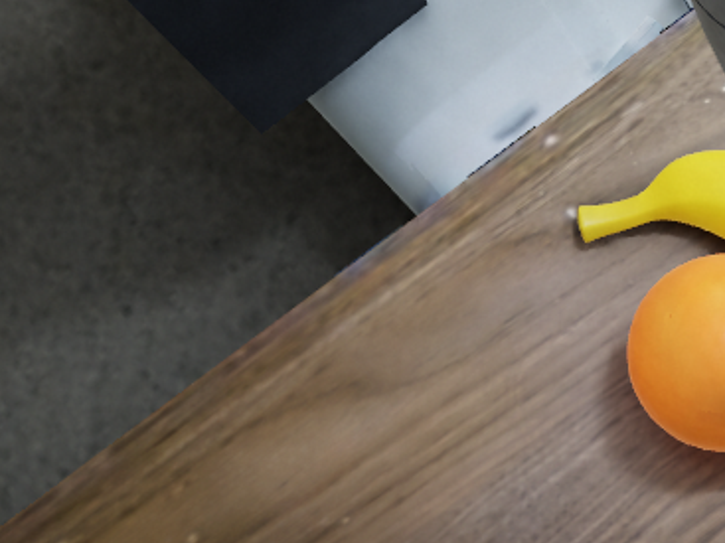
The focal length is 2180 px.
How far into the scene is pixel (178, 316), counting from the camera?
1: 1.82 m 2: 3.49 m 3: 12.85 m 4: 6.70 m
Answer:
1: 1.82 m
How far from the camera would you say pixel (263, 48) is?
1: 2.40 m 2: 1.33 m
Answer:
2: 1.33 m
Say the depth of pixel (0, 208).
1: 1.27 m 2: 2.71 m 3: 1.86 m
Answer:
3: 1.86 m
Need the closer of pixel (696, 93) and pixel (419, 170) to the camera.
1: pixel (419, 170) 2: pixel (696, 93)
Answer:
2: pixel (696, 93)
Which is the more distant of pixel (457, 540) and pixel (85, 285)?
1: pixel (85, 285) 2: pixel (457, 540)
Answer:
1: pixel (85, 285)
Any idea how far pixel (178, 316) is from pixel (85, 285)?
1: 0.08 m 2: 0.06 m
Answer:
1: 0.08 m
